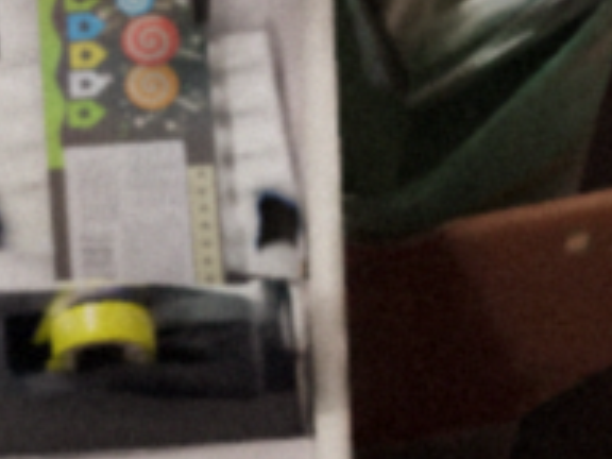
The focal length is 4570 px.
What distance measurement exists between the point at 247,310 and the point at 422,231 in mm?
169

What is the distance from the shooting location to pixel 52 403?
2065 millimetres

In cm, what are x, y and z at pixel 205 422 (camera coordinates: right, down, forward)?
(-4.6, 8.8, 209.5)

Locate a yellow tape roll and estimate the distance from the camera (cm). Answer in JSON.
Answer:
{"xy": [100, 323], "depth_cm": 205.6}

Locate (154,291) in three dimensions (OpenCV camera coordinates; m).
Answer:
(-0.069, 0.028, 2.092)

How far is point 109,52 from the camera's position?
85.78 inches

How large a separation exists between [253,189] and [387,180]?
267 millimetres

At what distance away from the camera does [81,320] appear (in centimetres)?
205.9

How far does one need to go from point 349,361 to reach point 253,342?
134 mm

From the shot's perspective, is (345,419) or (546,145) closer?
(345,419)

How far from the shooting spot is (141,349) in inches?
81.38

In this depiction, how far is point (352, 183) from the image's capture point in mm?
2420

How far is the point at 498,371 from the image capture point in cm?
225.1

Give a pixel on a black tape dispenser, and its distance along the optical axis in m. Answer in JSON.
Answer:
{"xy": [227, 361], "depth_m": 2.101}

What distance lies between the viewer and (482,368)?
2.248m

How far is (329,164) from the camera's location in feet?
7.102

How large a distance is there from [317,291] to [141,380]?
0.112m
